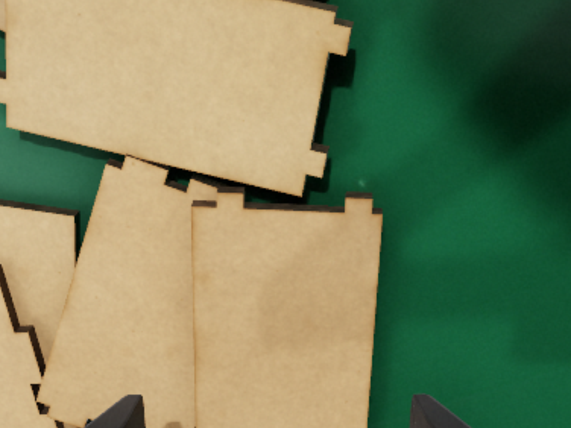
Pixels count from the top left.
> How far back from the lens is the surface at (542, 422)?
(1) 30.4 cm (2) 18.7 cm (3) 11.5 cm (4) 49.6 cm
(2) 18.7 cm
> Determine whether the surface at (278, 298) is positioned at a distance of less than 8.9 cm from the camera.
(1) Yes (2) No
(2) No
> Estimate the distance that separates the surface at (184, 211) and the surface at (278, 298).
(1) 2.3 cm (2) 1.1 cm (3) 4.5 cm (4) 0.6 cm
(1) 2.3 cm
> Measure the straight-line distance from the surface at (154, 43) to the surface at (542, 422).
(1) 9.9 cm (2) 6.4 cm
(1) 9.9 cm
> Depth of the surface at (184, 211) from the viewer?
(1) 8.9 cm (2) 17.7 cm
(2) 17.7 cm
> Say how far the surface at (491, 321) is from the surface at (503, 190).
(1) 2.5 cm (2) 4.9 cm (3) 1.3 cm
(1) 2.5 cm
